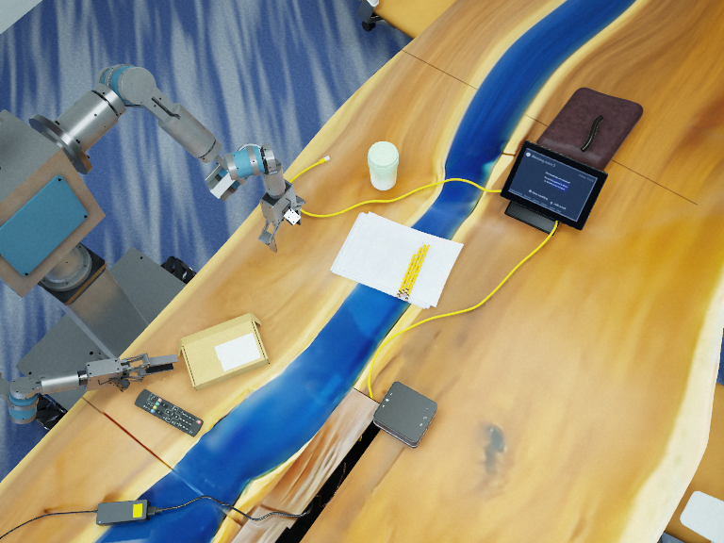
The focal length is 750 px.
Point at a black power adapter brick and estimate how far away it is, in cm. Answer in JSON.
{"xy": [134, 515], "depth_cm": 182.7}
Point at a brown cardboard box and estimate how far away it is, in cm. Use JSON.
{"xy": [238, 349], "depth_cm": 200.1}
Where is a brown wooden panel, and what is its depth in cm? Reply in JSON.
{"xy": [301, 472], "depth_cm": 187.8}
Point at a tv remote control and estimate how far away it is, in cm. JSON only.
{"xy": [161, 411], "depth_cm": 195.6}
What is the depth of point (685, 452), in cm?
187.8
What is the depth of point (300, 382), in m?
1.999
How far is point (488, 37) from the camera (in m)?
2.523
